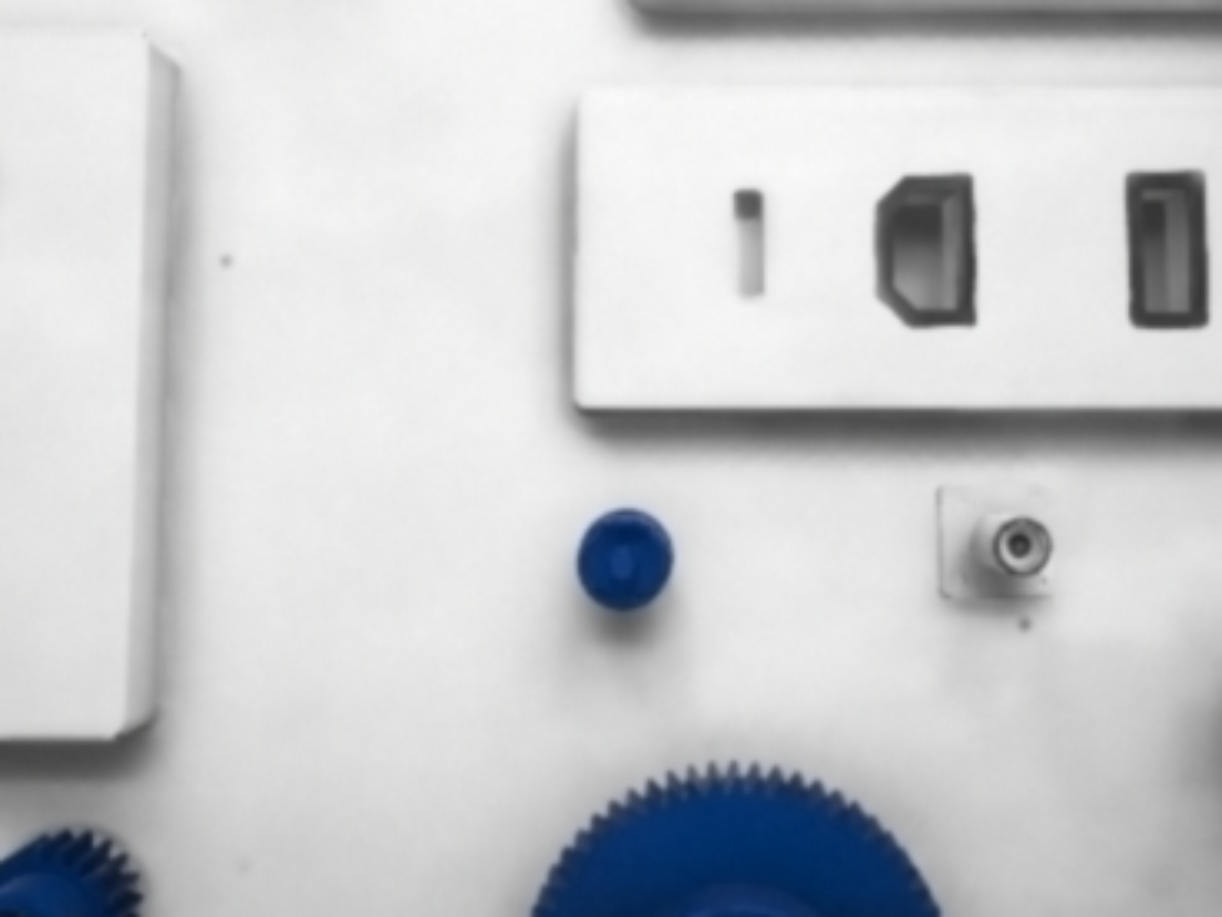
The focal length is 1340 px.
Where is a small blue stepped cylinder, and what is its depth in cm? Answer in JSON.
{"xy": [632, 579], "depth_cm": 19.6}
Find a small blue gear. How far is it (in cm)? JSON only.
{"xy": [71, 898], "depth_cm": 19.2}
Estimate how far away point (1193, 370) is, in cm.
20.4
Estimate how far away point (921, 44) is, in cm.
21.7
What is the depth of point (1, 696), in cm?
19.4
